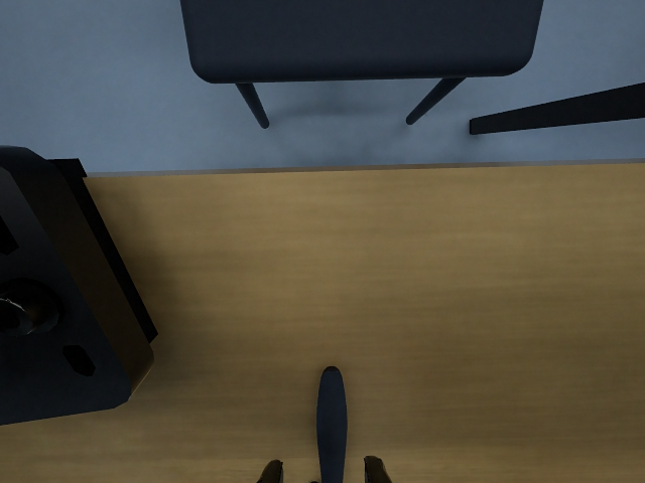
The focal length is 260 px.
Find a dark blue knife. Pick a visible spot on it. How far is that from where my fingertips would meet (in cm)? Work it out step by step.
Where the fingertips would meet: at (324, 474), depth ~ 8.0 cm
Dark blue knife: at (329, 395), depth ~ 10.3 cm
Ahead = object depth - fingertip depth = 10.3 - 8.0 = 2.3 cm
Right of the fingertips ~ 0.2 cm
Down from the fingertips ~ -1.1 cm
Straight-line distance = sqrt(ahead**2 + right**2 + down**2) = sqrt(2.3**2 + 0.2**2 + (-1.1)**2) = 2.6 cm
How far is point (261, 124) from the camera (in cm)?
69.4
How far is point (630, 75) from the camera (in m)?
0.717
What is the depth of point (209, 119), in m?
0.743
